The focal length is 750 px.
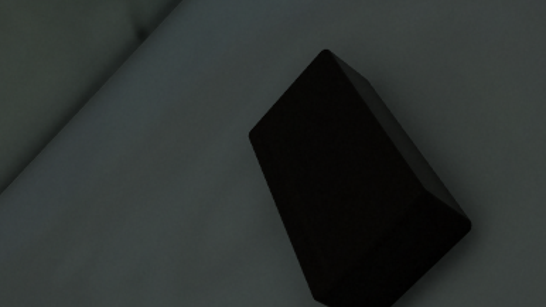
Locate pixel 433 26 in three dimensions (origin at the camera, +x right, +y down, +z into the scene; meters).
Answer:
(0.036, -0.029, 0.166)

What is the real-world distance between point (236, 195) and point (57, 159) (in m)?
0.148

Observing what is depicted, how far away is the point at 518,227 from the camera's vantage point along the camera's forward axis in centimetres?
12.3

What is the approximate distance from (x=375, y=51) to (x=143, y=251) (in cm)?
9.2

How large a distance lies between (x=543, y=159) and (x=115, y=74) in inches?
8.75

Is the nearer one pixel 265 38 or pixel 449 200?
pixel 449 200

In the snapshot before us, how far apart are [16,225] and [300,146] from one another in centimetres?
20.0

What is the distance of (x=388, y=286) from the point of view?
0.132m

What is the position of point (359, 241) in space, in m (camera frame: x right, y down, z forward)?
(0.015, 0.015, 0.128)

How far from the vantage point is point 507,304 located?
0.117 meters

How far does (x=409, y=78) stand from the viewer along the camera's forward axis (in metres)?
0.164

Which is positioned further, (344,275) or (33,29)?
(33,29)

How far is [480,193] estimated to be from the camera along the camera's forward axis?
13.3cm

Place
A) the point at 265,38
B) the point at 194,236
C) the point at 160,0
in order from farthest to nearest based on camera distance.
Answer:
1. the point at 160,0
2. the point at 265,38
3. the point at 194,236

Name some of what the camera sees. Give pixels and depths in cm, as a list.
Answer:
- dark brown block [337, 227]: 13.4 cm

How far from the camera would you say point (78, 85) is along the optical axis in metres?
0.321

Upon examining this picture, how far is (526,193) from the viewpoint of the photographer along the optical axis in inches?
4.91

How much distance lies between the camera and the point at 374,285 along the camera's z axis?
0.131m
